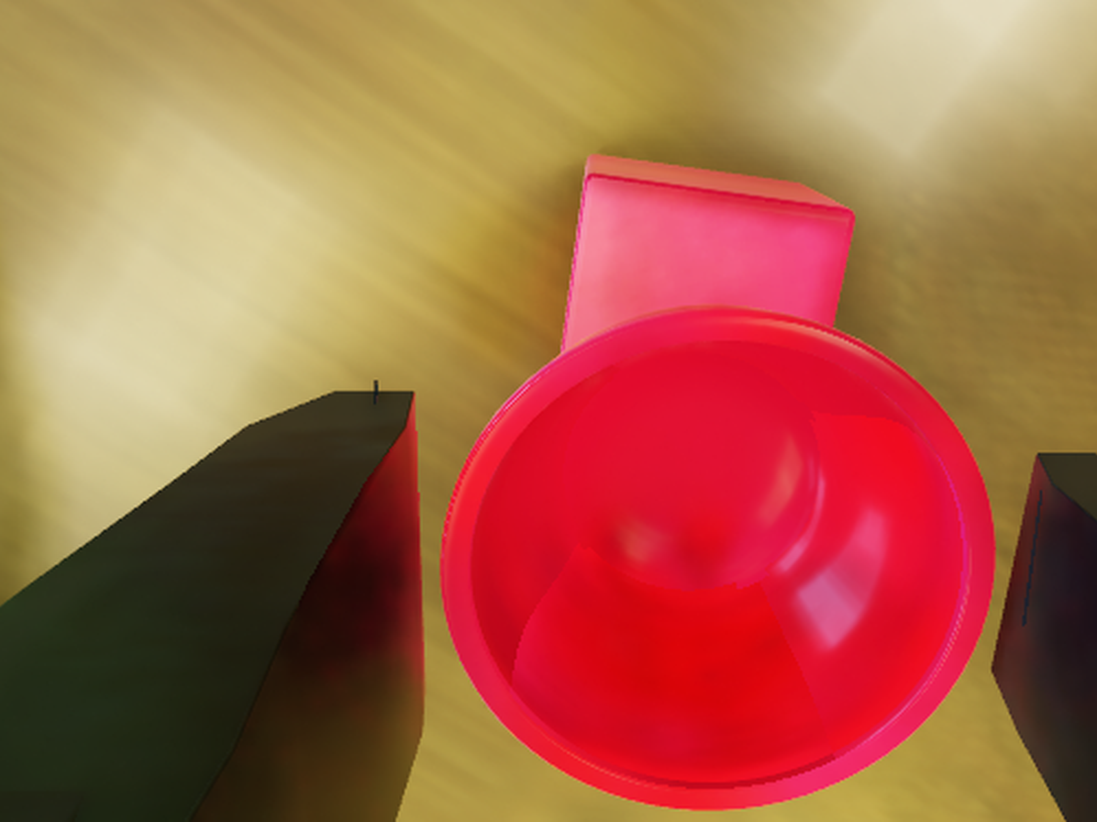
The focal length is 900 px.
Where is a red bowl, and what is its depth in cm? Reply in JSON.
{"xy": [801, 489], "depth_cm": 9.8}
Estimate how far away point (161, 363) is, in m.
0.129
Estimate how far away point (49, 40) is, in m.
0.119
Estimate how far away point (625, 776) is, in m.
0.081
